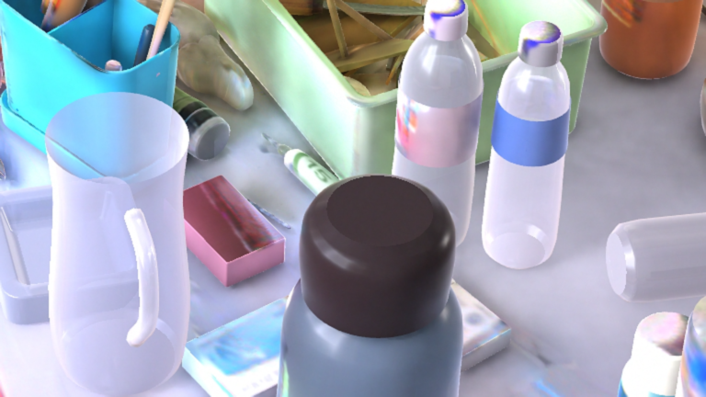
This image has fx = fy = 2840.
Depth-wise, which is further back, the small tube at (316, 174) or the big flask at (380, 243)? small tube
What distance is the olive-brown pointed strip at (381, 49) from the camera at? Answer in m. Number only. 2.37
I want to know how far pixel (24, 161) is from the camera. Answer in m. Number only. 2.30
Distance of the red packet at (234, 255) from the lens? Answer in m. Number only. 2.19
Estimate how far the olive-brown pointed strip at (381, 49) lies from the big flask at (380, 243) in the physical scene. Answer in m. Number only. 0.51
